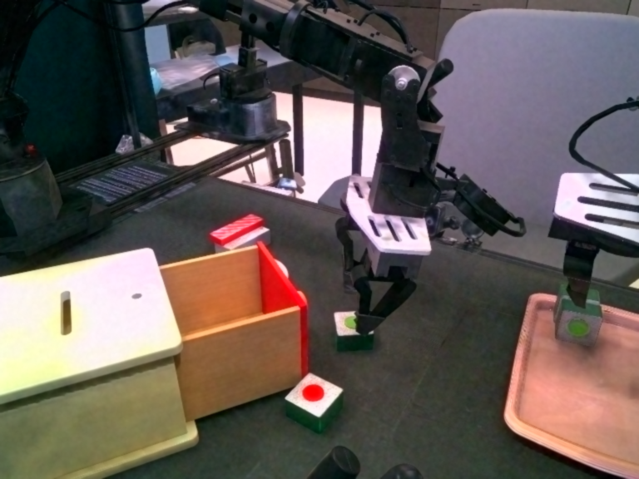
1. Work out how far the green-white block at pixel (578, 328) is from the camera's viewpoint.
about 51 centimetres
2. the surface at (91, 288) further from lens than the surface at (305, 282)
no
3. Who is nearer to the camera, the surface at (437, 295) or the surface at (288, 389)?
the surface at (288, 389)
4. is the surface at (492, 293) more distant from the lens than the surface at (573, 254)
yes
